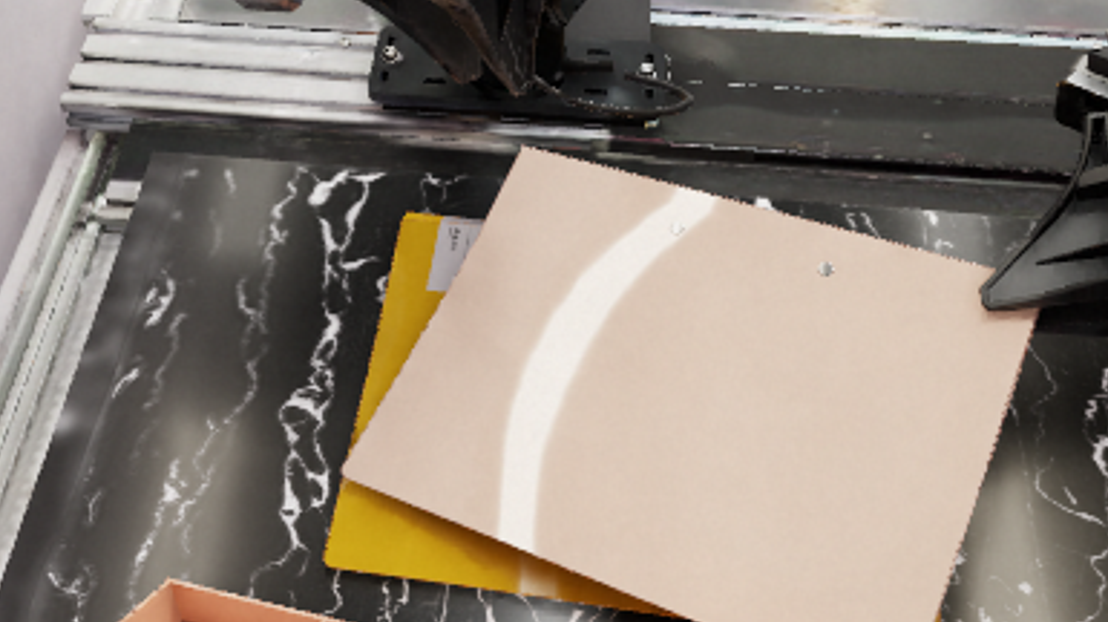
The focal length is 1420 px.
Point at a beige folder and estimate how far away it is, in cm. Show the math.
Position in the image: (671, 361)
Edge pixels: (452, 284), (975, 499)
Apparent size = √((975 - 452)² + (499 - 284)²) = 565 px
True size ≈ 30.6 cm
Depth = focal length · true size / apparent size = 1420 · 30.6 / 565 = 76.9 cm
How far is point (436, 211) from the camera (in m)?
0.92
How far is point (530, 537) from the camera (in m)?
0.73
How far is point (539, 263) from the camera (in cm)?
83.4
